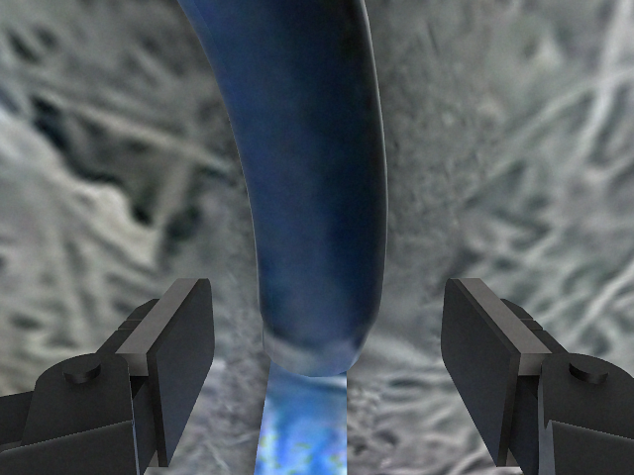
depth from camera for the point at (475, 239)
(Unit: centimetres) Answer: I'd say 13.8 centimeters.
Where along the depth axis is the curved dark blue handle @ (309, 285), counting from the camera, in centimetres? Answer: The depth is 11.2 centimeters.
The point at (398, 123) is how far from the camera, in centimetres? Answer: Roughly 12.0 centimeters from the viewpoint.
How far does the point at (428, 40) lie from the point of view of this shot, in centimetres? Answer: The camera is 11.0 centimeters from the point at (428, 40).
Estimate depth: the point at (509, 337). (Unit: centimetres) Answer: Maybe 7.9 centimeters.
Camera-to-point at (428, 59) range, in centimetres? Answer: The camera is 11.2 centimeters from the point at (428, 59).
Tell me the distance between the point at (347, 171) and the curved dark blue handle @ (309, 285). (Unit: centimetres) Answer: 3.0 centimeters or so.
How far does the camera sit from the point at (347, 171), in centimetres? Answer: It's 9.9 centimeters away.
